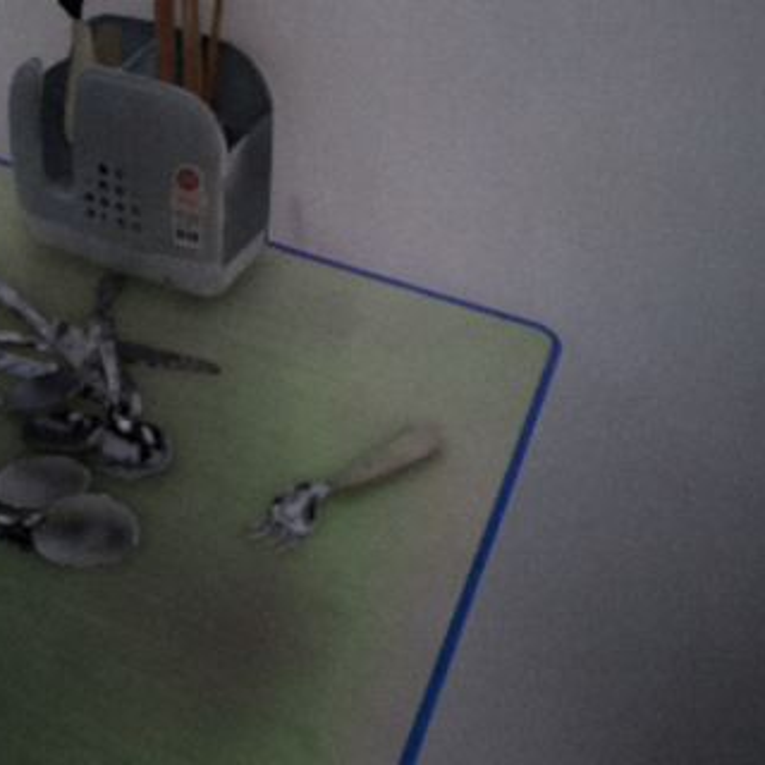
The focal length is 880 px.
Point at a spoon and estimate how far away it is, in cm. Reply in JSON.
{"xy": [72, 529], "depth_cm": 45.7}
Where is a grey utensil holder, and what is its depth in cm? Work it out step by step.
Location: (194, 182)
Edges: (7, 115), (270, 181)
Size in the image = √((270 - 7)² + (181 - 115)²) = 271 px
True size ≈ 18.5 cm
Distance from the camera = focal length · true size / size in the image = 880 · 18.5 / 271 = 60.1 cm
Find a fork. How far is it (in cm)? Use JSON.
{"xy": [302, 515], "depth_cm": 47.8}
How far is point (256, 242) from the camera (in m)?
0.65
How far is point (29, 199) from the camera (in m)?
0.64
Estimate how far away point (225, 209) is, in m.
0.57
